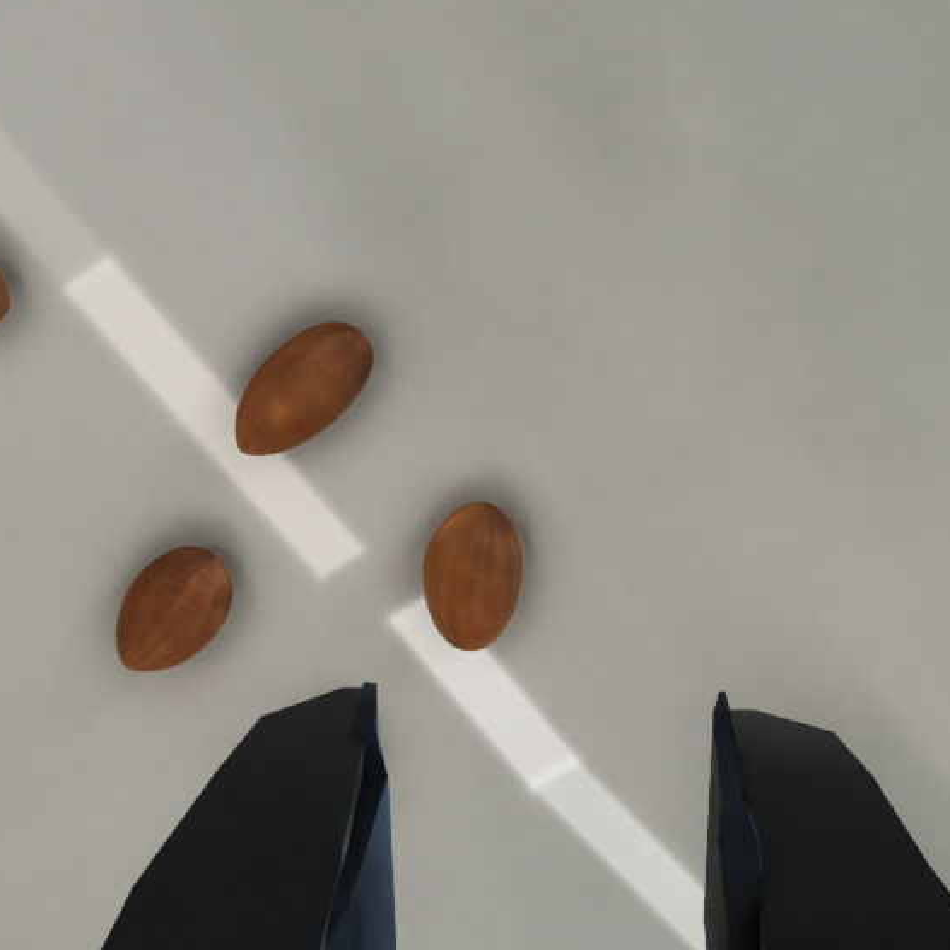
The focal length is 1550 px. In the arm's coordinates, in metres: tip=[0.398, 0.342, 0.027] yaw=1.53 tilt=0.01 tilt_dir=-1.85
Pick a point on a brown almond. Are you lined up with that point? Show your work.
Brown almond: pixel (474, 537)
Going straight down, the gripper lands at: (554, 541)
Offset right in the image ≈ -0.009 m
Offset up in the image ≈ 0.005 m
Image right, in the arm's axes = (cos(yaw), sin(yaw)) = (cos(1.53), sin(1.53)) = (0.041, 0.999)
Image up, in the arm's axes = (-sin(yaw), cos(yaw)) = (-0.999, 0.041)
Move = offset right · image right + offset up · image up = -0.009 · (0.041, 0.999) + 0.005 · (-0.999, 0.041) = (-0.005, -0.009) m
Target = tip + move = (0.398, 0.342) + (-0.005, -0.009) = (0.393, 0.333) m
Distance to move = √((-0.005)² + (-0.009)²) = 0.010 m
Lined up (within 0.02 m)? 0.010 < 0.02, so yes
